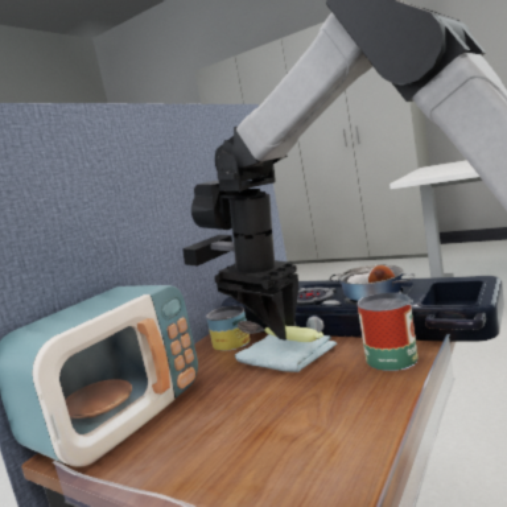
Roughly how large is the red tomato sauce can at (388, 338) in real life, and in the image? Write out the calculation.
Real size ~ 10.4 cm
Endpoints: (384, 293), (391, 371)
Size in the image = sqrt((391 - 384)**2 + (371 - 293)**2) = 78 px
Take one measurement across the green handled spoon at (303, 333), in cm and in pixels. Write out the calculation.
Real size ~ 5.1 cm
Endpoints: (286, 332), (321, 336)
Size in the image = sqrt((321 - 286)**2 + (336 - 332)**2) = 35 px
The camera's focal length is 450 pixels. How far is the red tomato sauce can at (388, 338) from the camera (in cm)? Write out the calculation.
Depth = focal length * real size / size in the image = 450 * 10.4 / 78 = 60.0 cm
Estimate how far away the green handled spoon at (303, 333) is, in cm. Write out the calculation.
Depth = focal length * real size / size in the image = 450 * 5.1 / 35 = 65.6 cm
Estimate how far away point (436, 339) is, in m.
0.627
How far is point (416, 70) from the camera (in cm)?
40.3
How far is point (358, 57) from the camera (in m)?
0.453
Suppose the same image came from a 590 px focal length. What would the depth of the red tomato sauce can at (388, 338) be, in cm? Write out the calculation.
Depth = focal length * real size / size in the image = 590 * 10.4 / 78 = 78.7 cm
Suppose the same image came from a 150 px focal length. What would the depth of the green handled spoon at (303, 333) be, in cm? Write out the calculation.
Depth = focal length * real size / size in the image = 150 * 5.1 / 35 = 21.9 cm
